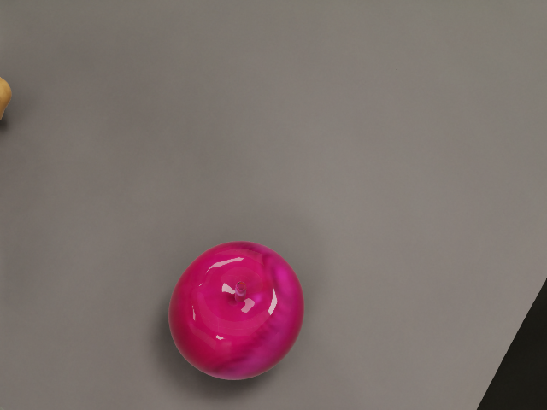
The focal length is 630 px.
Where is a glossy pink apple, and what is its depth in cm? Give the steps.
Pixel: (249, 335)
Opposite edges: (187, 360), (286, 261)
Apparent span = √((286 - 187)² + (360 - 261)²) = 140 px
True span ≈ 8.0 cm
Distance = focal length × true span / apparent span = 630 × 8.0 / 140 = 36.0 cm
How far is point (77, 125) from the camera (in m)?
0.468
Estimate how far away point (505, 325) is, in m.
0.428
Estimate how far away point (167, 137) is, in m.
0.471
